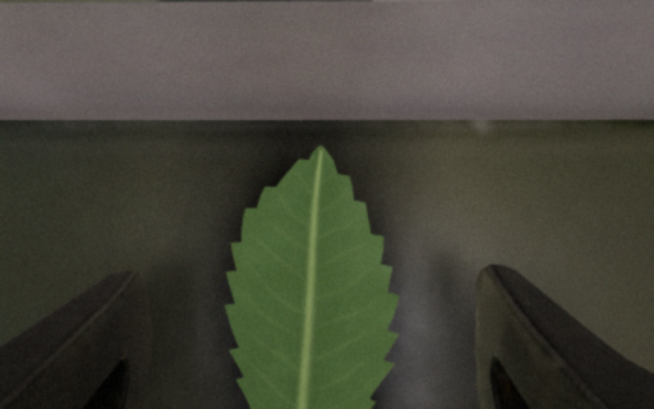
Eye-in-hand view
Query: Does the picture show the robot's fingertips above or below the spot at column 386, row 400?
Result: The robot's fingertips appear above the spot at column 386, row 400 in the picture.
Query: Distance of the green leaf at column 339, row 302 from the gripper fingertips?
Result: 3.8 cm in a straight line.
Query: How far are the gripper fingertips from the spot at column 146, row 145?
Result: That's about 6.8 cm.
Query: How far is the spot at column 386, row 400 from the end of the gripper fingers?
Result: 4.9 cm in a straight line.
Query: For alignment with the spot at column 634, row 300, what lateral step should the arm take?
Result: I'd say 7.2 cm to the right.
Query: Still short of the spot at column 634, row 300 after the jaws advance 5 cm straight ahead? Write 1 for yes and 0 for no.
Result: 0
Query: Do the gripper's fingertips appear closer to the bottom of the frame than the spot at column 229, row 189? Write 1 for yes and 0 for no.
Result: 1.
